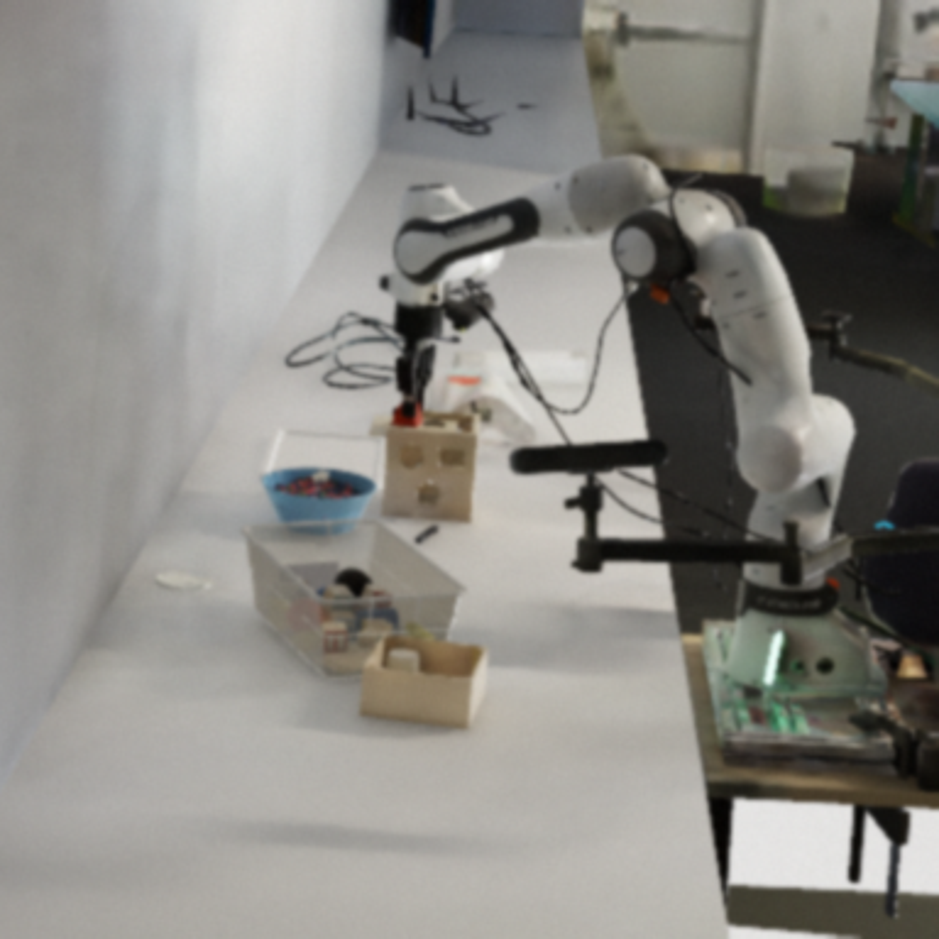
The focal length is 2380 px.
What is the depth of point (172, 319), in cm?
356.9
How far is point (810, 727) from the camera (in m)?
3.137
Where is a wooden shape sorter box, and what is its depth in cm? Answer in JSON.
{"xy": [448, 468], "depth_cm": 365.8}
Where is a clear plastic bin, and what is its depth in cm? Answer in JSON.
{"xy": [299, 546], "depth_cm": 321.9}
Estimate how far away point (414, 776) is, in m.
2.666
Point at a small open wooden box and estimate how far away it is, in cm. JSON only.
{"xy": [441, 671], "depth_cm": 294.0}
